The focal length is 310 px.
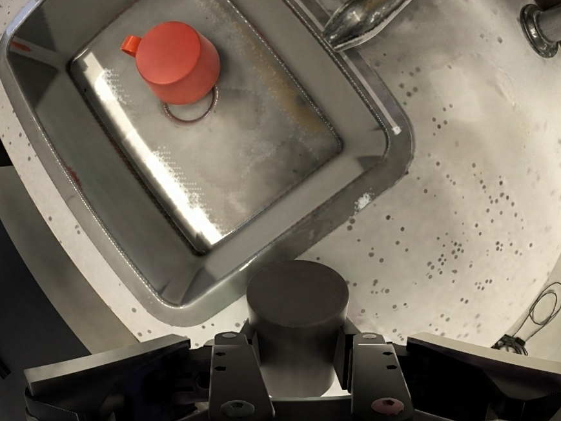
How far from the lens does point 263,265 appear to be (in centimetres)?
16.5

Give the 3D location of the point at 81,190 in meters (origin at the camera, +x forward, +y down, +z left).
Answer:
(0.155, -0.011, 0.116)

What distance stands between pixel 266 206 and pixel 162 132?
98 millimetres

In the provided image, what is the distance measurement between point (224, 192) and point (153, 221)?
5.7cm

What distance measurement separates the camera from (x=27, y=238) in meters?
0.71

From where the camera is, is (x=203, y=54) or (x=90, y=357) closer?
(x=90, y=357)

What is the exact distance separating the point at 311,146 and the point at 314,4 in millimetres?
105

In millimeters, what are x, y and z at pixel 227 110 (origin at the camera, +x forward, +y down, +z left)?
(218, -74, 39)

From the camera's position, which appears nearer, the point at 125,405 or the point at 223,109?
the point at 125,405

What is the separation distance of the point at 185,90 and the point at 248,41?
65mm

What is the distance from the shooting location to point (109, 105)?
21.2 centimetres

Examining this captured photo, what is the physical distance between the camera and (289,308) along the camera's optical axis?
115 mm

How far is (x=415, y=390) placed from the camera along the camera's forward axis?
0.273ft

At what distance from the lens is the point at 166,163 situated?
0.22 m

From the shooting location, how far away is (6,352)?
0.78 meters

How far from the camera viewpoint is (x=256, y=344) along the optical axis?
11.7 centimetres
